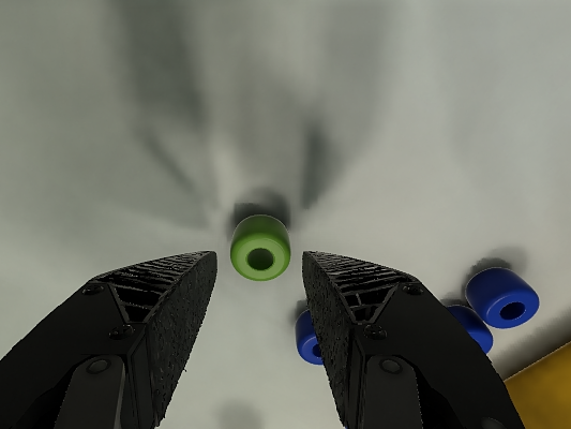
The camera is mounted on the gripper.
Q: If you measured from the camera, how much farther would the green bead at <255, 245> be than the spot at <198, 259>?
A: 0.025m.
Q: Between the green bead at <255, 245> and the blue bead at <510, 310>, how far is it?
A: 0.137m.
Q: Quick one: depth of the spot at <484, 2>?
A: 0.118m.
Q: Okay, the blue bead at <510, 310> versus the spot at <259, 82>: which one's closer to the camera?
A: The spot at <259, 82>.
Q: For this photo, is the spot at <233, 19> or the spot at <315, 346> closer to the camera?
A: The spot at <233, 19>.
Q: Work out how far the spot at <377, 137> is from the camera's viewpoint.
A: 0.139m.
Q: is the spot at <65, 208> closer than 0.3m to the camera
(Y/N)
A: Y.
